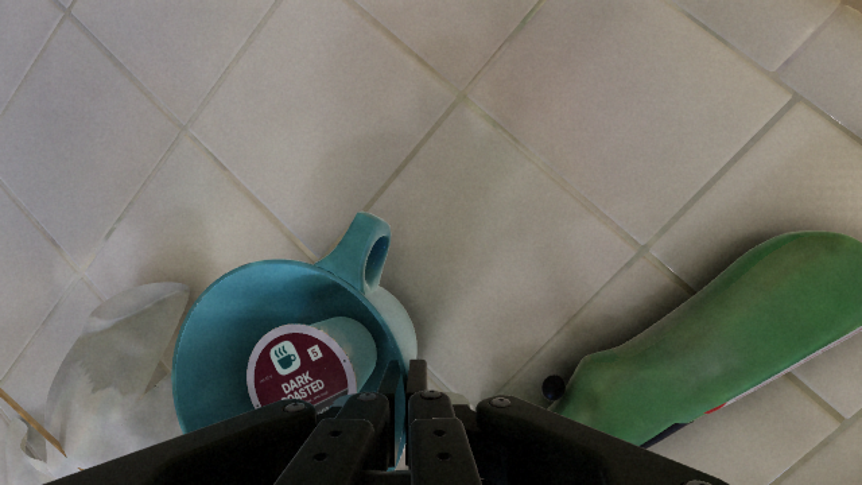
> At what distance from the camera does the wooden stick @ (7, 400) appear? In inches, please.
8.0
> Along the hand's up/down axis, how far is the wooden stick @ (7, 400) from the gripper's pointing line? In inches, please. Use signs: + is up.
-0.8
> lateral delta fingertips to the wooden stick @ (7, 400)
In inches, please. Positive means left.
7.6
